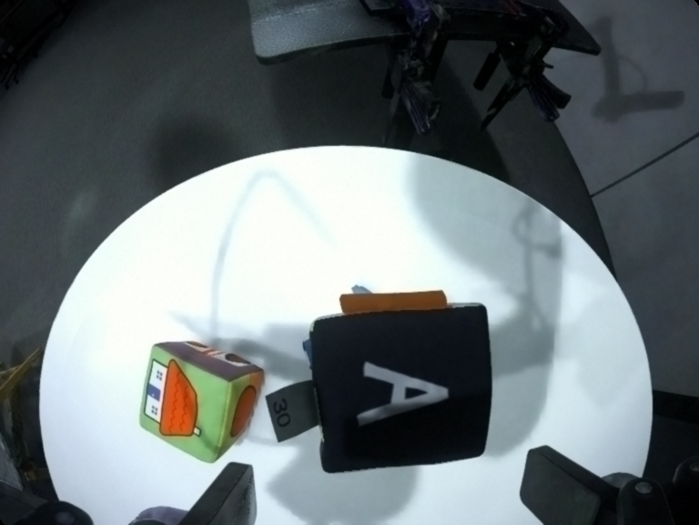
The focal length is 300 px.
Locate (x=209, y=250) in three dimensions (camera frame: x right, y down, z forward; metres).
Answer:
(-0.143, -0.013, 0.284)

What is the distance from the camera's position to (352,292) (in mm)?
278

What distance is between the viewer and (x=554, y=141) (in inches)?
44.67

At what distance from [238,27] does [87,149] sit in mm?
1102

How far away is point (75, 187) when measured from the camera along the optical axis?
109.8 centimetres

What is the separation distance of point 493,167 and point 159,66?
1852mm

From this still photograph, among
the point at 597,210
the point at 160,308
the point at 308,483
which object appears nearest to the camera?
the point at 308,483

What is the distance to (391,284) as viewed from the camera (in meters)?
0.28

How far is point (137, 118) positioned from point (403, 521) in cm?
181.0

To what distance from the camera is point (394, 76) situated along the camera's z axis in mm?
352

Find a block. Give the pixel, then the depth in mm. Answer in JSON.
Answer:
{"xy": [428, 368], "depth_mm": 113}

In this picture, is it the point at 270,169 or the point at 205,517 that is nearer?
the point at 205,517

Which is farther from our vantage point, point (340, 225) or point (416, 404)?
point (340, 225)

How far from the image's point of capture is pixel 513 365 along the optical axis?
0.872 ft

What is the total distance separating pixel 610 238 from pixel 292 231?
146.7cm

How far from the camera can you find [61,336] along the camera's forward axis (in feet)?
0.87

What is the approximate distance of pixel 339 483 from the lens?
246 mm

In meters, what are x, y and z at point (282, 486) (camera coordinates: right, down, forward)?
(-0.070, 0.232, 0.245)
